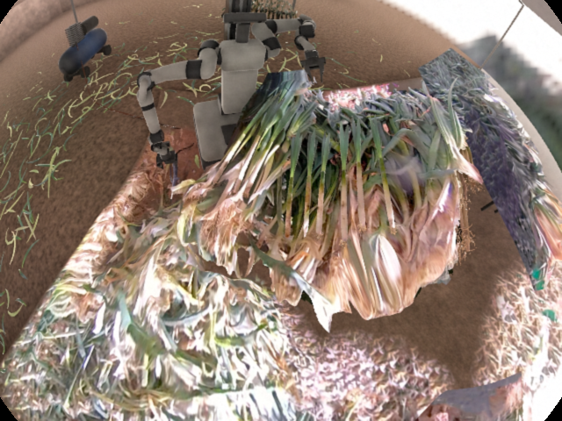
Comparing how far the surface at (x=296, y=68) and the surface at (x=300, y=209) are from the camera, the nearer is the surface at (x=300, y=209).
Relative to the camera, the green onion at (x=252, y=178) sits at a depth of 34.8 inches.
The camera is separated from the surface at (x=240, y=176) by 35.4 inches.
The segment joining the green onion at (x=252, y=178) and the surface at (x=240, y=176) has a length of 2.1 inches.
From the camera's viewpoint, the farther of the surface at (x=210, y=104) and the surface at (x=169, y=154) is the surface at (x=210, y=104).
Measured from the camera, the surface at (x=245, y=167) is 35.7 inches away.
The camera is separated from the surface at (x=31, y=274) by 31.1 inches.
